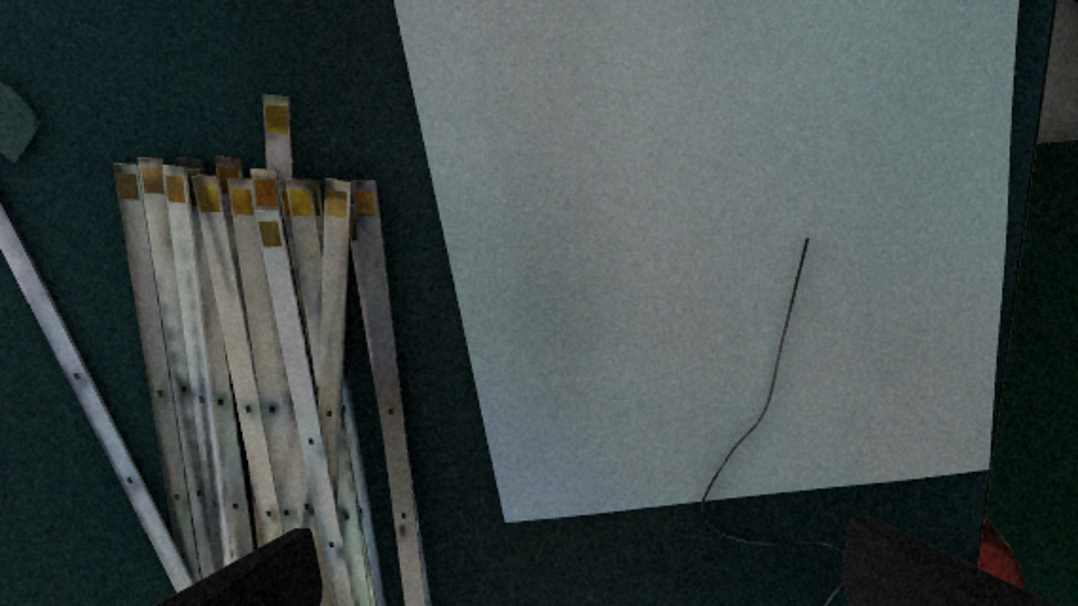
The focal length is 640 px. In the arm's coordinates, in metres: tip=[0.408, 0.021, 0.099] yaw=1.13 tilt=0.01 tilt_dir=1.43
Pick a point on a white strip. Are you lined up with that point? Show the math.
White strip: pixel (277, 286)
Where the gripper would land: (564, 291)
Error right in the image ≈ -0.105 m
Error up in the image ≈ 0.010 m
Image right, in the arm's axes = (cos(yaw), sin(yaw)) = (cos(1.13), sin(1.13)) = (0.427, 0.904)
Image up, in the arm's axes = (-sin(yaw), cos(yaw)) = (-0.904, 0.427)
Move = error right × image right + error up × image up = -0.105 × (0.427, 0.904) + 0.010 × (-0.904, 0.427) = (-0.054, -0.091) m
Goal = tip + move = (0.408, 0.021) + (-0.054, -0.091) = (0.354, -0.070) m
Length of the move = √((-0.054)² + (-0.091)²) = 0.106 m
Lined up (within 0.02 m)? 0.106 ≥ 0.02, so no
